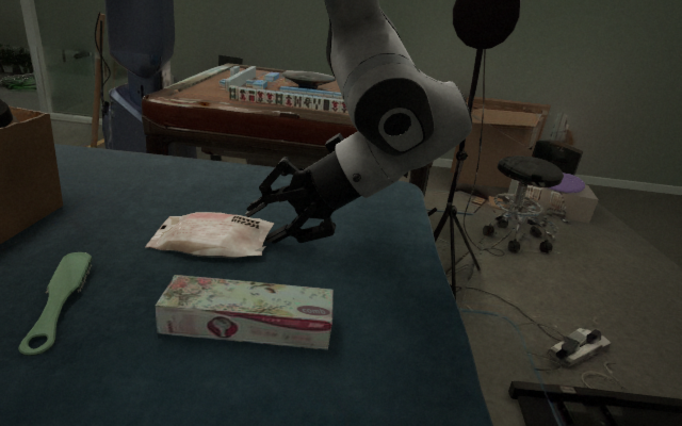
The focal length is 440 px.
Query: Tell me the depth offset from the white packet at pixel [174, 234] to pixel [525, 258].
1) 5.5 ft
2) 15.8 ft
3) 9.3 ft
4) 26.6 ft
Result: 1)
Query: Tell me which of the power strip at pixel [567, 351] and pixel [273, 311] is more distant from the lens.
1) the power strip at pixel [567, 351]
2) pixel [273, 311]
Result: 1)
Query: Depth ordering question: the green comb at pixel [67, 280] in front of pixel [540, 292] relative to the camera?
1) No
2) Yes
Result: 2)
